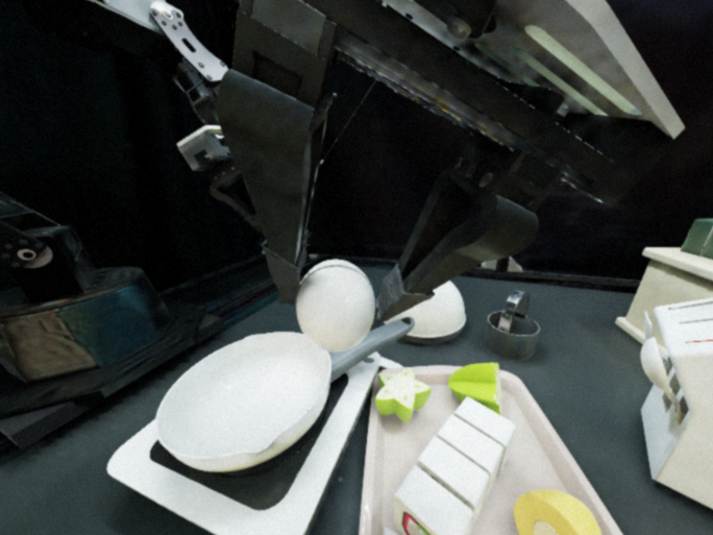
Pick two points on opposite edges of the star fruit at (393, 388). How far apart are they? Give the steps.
Actual size ≈ 4.6 cm
Opposite edges: (378, 373), (415, 410)
Size in the image = √((415 - 378)² + (410 - 373)²) = 52 px
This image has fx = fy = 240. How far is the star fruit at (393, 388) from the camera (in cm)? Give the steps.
Distance = focal length × actual size / size in the image = 240 × 4.6 / 52 = 21.2 cm
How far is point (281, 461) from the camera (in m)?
0.16
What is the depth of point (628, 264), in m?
0.44
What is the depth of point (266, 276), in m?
0.58
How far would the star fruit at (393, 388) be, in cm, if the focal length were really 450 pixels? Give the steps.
Distance = focal length × actual size / size in the image = 450 × 4.6 / 52 = 39.8 cm
